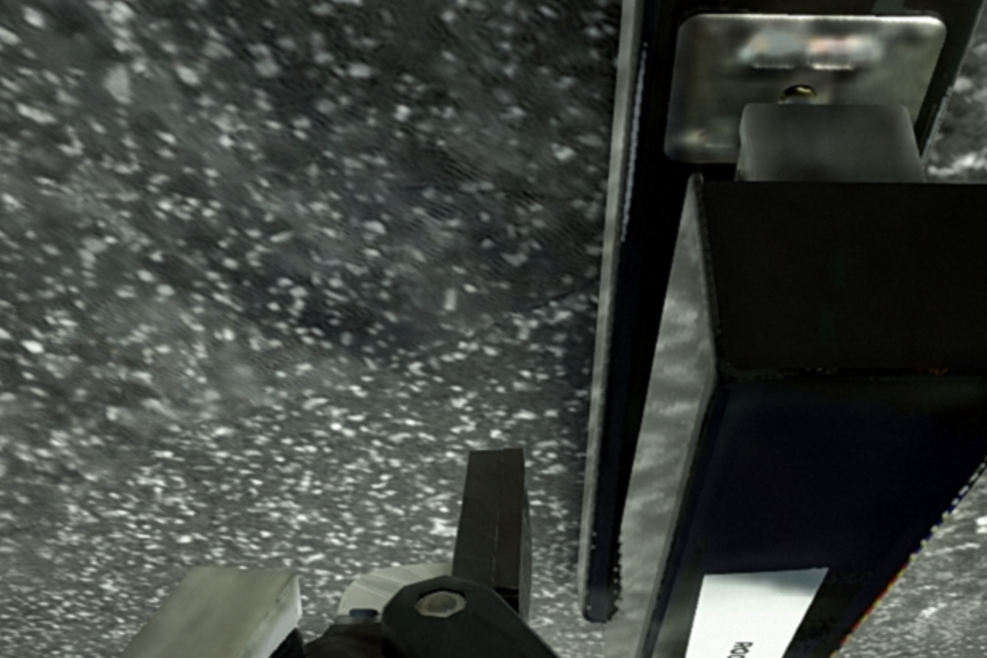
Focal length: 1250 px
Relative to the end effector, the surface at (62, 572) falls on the left.
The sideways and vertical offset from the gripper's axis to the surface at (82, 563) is 4.8 inches left and 1.9 inches down.
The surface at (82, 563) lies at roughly 9.9 inches from the camera.
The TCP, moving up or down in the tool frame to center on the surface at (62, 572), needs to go 2.0 inches down.
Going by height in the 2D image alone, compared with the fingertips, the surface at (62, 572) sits lower.
